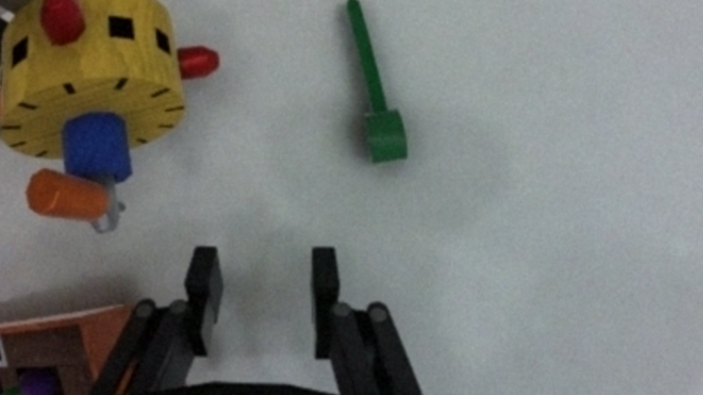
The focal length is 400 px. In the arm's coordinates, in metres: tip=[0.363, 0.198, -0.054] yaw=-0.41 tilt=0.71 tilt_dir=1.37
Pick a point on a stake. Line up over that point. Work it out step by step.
Stake: pixel (390, 140)
Spot straight below the gripper: (289, 263)
Gap right in the image ≈ 0.043 m
Gap up in the image ≈ 0.047 m
Image right, in the arm's axes = (cos(yaw), sin(yaw)) = (cos(-0.41), sin(-0.41)) = (0.917, -0.399)
Image up, in the arm's axes = (-sin(yaw), cos(yaw)) = (0.399, 0.917)
Move = gap right × image right + gap up × image up = 0.043 × (0.917, -0.399) + 0.047 × (0.399, 0.917) = (0.058, 0.026) m
Goal = tip + move = (0.363, 0.198) + (0.058, 0.026) = (0.421, 0.224) m
Length of the move = √(0.058² + 0.026²) = 0.064 m
Already lined up (within 0.02 m)? 0.064 ≥ 0.02, so no
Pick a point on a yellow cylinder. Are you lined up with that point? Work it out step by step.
Yellow cylinder: pixel (61, 108)
Spot straight below the gripper: (289, 263)
Gap right in the image ≈ -0.057 m
Gap up in the image ≈ 0.051 m
Image right, in the arm's axes = (cos(yaw), sin(yaw)) = (cos(-0.41), sin(-0.41)) = (0.917, -0.399)
Image up, in the arm's axes = (-sin(yaw), cos(yaw)) = (0.399, 0.917)
Move = gap right × image right + gap up × image up = -0.057 × (0.917, -0.399) + 0.051 × (0.399, 0.917) = (-0.032, 0.070) m
Goal = tip + move = (0.363, 0.198) + (-0.032, 0.070) = (0.331, 0.268) m
Length of the move = √((-0.032)² + 0.070²) = 0.077 m
Lined up (within 0.02 m)? 0.077 ≥ 0.02, so no
